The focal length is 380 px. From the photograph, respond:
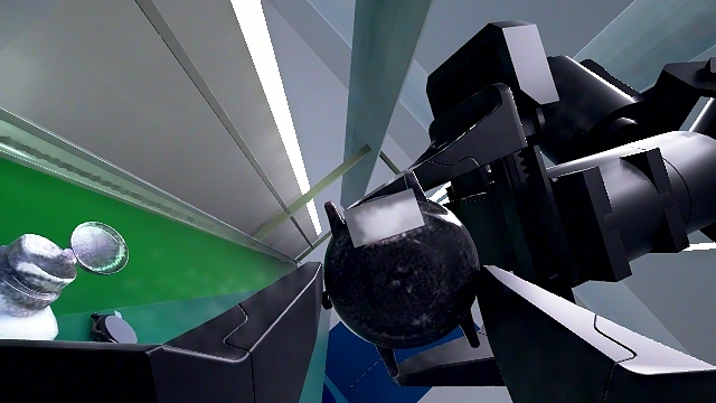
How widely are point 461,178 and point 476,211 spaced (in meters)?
0.024

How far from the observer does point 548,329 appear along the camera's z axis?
72 millimetres

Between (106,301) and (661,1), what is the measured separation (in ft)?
2.690

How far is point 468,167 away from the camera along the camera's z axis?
14.7 cm

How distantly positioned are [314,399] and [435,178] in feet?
2.740

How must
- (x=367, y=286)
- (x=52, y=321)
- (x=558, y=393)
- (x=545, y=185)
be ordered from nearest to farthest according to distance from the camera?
(x=558, y=393), (x=367, y=286), (x=545, y=185), (x=52, y=321)

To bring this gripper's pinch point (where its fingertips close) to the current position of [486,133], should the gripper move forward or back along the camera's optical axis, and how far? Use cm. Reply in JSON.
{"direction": "forward", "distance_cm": 3.8}

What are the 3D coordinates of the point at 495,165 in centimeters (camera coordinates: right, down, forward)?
(6.5, -1.7, 17.9)

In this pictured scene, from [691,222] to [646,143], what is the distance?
0.044 m

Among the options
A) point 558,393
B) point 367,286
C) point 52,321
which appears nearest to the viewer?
point 558,393

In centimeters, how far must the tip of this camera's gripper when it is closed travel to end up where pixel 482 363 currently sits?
6.4

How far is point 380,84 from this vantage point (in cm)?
142.2

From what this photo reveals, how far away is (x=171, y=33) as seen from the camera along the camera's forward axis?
20.67 inches

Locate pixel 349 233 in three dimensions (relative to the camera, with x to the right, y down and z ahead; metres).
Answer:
(-0.002, 0.009, 0.106)

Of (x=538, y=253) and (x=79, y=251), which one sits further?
(x=79, y=251)

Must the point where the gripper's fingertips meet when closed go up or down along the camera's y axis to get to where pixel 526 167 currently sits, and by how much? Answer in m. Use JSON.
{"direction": "up", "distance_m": 0.039}

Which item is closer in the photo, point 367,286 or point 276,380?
point 276,380

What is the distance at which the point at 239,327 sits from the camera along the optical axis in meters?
0.066

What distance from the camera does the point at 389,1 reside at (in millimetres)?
1036

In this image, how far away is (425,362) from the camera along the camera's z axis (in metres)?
0.151

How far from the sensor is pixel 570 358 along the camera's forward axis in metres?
0.066

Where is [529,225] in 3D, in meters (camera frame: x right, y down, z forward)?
(0.080, 0.011, 0.175)

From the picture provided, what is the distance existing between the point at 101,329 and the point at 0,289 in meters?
0.209

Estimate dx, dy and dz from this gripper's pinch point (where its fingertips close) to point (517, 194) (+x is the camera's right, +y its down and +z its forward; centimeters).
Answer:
(6.4, -2.7, 6.5)

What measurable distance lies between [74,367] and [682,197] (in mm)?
228

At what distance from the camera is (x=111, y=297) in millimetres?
441

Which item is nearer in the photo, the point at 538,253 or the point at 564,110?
the point at 538,253
